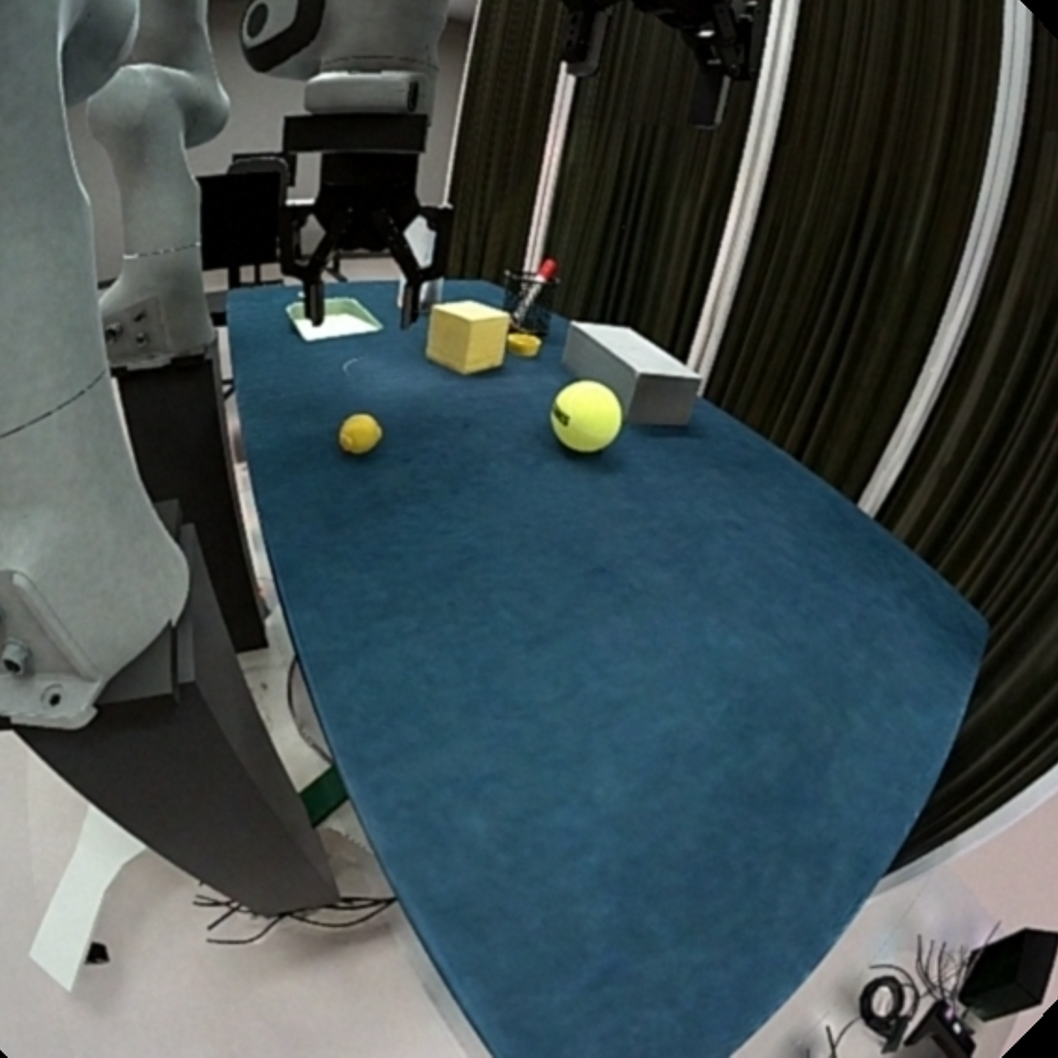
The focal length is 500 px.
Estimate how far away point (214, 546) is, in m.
0.73
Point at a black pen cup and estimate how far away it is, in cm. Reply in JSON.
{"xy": [541, 333], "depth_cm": 77.6}
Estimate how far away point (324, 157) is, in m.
0.28
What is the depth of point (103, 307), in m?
0.46
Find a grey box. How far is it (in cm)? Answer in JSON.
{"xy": [604, 356], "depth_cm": 57.7}
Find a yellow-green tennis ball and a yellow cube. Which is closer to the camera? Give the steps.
Yellow-green tennis ball: at (595, 415), depth ≈ 43.9 cm
Yellow cube: at (470, 333), depth ≈ 56.6 cm
Comparison: 43.9 < 56.6
Closer: yellow-green tennis ball
